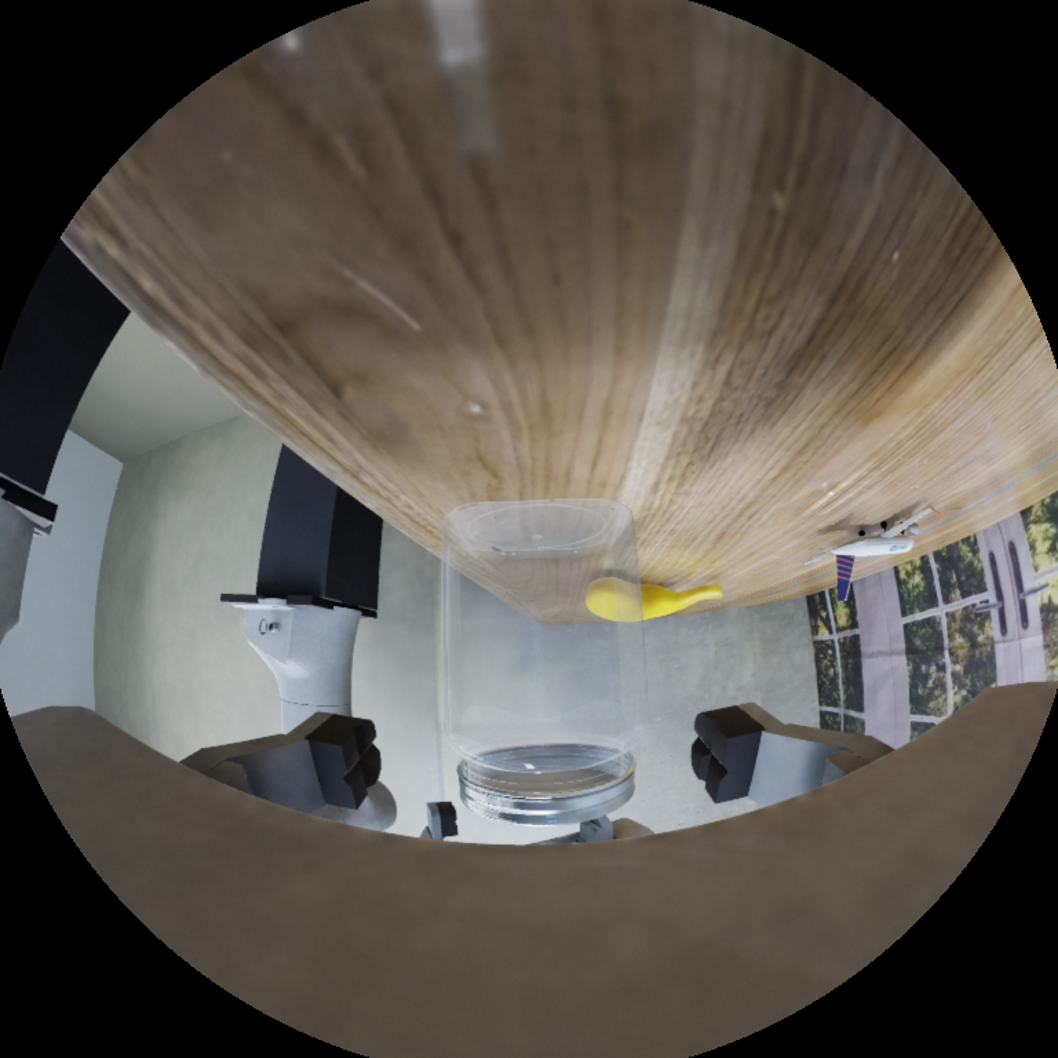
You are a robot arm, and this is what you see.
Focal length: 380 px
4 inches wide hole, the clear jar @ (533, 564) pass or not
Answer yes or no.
Yes.
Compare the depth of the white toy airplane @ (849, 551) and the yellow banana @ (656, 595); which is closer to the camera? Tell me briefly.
I'd say the white toy airplane.
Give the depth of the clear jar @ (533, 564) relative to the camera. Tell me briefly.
Approximately 5.6 inches.
